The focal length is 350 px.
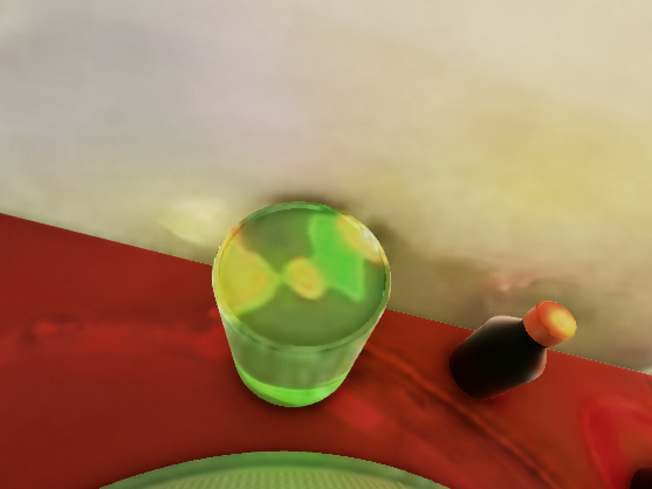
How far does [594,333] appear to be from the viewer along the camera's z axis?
23.5 centimetres

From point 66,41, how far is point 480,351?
0.256 metres

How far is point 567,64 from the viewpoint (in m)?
0.114

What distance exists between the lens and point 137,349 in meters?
0.227

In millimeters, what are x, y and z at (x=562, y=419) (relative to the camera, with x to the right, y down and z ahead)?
(162, 120, 229)

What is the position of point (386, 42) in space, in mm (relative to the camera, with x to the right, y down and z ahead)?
(22, -71, 122)

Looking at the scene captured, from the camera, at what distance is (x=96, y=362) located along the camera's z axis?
219mm

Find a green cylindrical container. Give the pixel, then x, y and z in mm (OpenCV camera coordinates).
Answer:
(314, 317), at (-4, 31, 148)

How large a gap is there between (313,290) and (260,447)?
11.2 centimetres

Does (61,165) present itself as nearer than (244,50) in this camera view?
No

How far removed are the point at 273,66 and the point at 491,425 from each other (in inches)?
9.60

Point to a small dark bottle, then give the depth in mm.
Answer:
(507, 367), 190 mm

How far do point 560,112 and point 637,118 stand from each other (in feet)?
0.086

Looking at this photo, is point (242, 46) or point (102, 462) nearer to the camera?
point (242, 46)

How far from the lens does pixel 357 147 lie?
15.9 centimetres

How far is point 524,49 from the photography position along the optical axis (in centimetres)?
11.4

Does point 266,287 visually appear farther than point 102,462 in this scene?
No

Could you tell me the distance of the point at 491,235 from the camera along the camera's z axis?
184 mm

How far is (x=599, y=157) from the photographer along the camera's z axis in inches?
5.37
